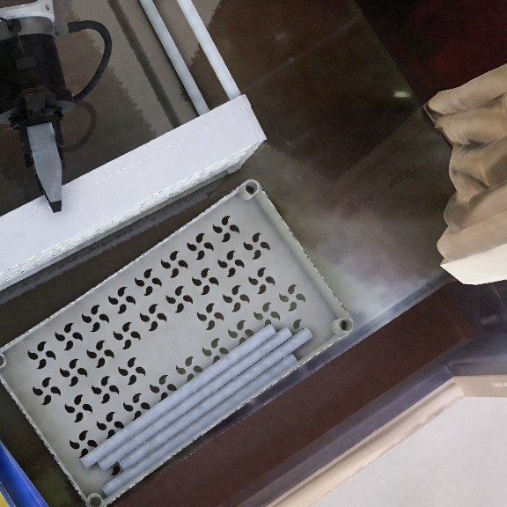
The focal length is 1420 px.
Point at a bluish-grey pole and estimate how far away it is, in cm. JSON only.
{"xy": [200, 426], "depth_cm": 156.3}
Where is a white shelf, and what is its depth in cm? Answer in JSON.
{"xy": [85, 210], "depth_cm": 138.9}
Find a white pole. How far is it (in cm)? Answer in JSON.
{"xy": [215, 63], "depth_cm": 142.7}
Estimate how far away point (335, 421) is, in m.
1.821
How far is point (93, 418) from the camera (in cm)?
156.0
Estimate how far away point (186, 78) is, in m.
1.606
